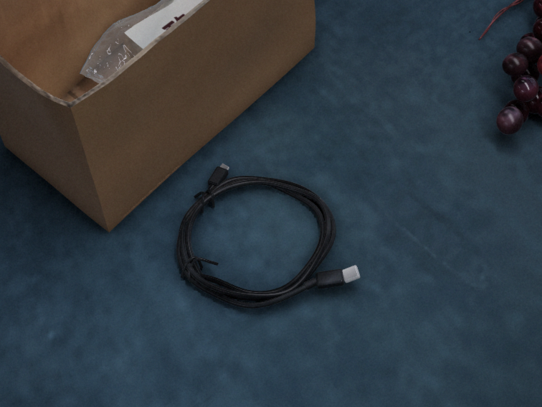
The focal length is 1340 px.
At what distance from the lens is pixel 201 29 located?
0.92 meters

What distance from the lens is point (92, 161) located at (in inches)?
36.17

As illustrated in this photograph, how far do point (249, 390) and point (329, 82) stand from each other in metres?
0.27

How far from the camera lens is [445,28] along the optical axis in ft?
3.55

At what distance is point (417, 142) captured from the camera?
1.02m

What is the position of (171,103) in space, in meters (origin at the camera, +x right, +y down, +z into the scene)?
(-0.070, -0.071, 0.952)

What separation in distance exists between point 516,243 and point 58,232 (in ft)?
1.10

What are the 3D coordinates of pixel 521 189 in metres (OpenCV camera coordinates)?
(0.184, -0.010, 0.988)

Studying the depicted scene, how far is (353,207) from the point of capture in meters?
0.99

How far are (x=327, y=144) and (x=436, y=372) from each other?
0.21 metres

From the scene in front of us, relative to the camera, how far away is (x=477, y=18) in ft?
3.56

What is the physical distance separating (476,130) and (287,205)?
0.16 meters

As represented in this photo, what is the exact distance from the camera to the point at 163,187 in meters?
1.01

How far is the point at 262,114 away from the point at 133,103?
159 millimetres

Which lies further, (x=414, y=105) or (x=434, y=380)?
(x=414, y=105)

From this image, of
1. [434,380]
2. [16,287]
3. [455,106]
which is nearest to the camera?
[434,380]

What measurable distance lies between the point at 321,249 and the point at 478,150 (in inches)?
5.88

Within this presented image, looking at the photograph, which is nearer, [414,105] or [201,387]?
[201,387]

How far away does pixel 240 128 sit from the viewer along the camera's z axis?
1038mm

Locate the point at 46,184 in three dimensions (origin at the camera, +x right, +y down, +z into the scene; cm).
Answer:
(-17.1, -1.5, 102.1)

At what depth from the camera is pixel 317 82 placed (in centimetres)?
105.9

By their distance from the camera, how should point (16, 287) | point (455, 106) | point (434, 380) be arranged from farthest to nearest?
point (455, 106)
point (16, 287)
point (434, 380)
